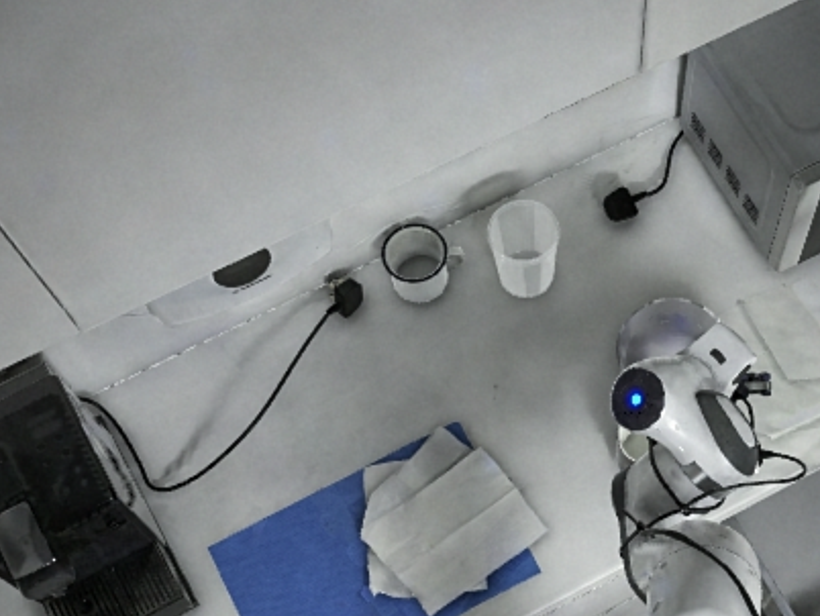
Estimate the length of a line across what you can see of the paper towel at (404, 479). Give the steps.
Real size ≈ 16.1 cm
Edge pixels: (365, 511), (456, 438)
Size in the image = sqrt((456 - 365)^2 + (511 - 438)^2) = 117 px
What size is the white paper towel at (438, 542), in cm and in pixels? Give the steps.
Real size ≈ 20.1 cm
Edge pixels: (394, 574), (515, 487)
Size in the image = sqrt((515 - 394)^2 + (574 - 487)^2) = 149 px
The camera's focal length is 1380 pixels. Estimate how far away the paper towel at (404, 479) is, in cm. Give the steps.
Distance from the camera = focal length * real size / size in the image = 1380 * 16.1 / 117 = 189.9 cm
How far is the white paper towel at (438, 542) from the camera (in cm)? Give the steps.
Distance from the camera = focal length * real size / size in the image = 1380 * 20.1 / 149 = 186.2 cm
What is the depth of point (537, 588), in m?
1.862
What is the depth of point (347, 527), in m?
1.892
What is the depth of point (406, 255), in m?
2.021
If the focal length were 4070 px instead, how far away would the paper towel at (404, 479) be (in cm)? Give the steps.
Distance from the camera = focal length * real size / size in the image = 4070 * 16.1 / 117 = 560.1 cm
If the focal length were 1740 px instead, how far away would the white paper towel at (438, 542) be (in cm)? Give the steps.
Distance from the camera = focal length * real size / size in the image = 1740 * 20.1 / 149 = 234.7 cm
